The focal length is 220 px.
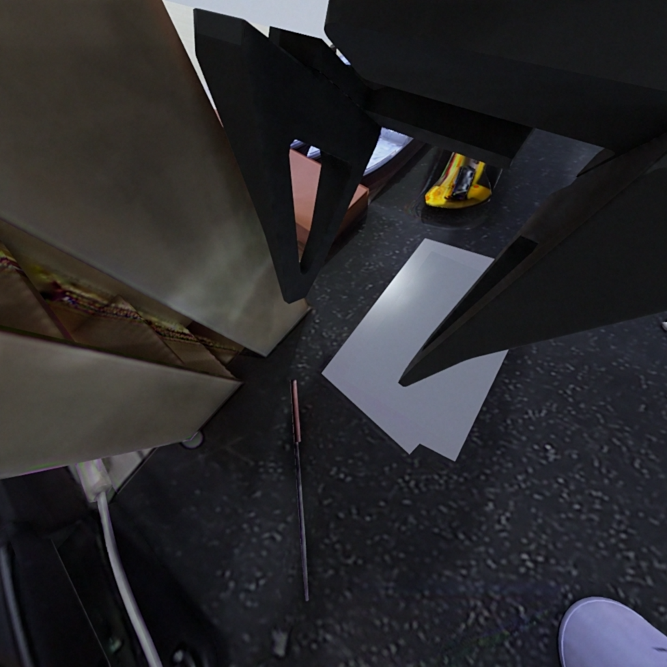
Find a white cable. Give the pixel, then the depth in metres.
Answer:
[91, 481], 0.141 metres

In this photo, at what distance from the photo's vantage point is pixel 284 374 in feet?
0.58

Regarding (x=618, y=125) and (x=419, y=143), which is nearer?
(x=618, y=125)

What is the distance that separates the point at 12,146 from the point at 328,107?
0.07 meters

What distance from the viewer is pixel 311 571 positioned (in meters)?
0.14

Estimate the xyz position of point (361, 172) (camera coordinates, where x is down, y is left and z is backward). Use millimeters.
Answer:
(-70, -12, -94)

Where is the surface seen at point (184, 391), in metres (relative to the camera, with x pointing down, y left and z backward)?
(0.034, 0.088, -0.127)

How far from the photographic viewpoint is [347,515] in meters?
0.14

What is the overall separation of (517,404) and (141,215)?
0.735 ft

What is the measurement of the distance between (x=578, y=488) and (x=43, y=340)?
26.7 centimetres

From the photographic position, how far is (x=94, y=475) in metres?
0.14

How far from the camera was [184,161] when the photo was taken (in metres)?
0.06

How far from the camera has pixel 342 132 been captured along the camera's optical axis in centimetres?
7.3

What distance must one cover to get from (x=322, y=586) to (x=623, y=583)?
169 mm

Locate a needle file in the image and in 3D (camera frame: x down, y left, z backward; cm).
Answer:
(296, 413), at (6.0, 2.8, -16.0)

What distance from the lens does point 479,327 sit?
4.8cm

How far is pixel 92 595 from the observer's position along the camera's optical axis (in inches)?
4.98

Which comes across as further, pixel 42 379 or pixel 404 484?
pixel 404 484

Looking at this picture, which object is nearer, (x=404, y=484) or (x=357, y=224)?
(x=404, y=484)
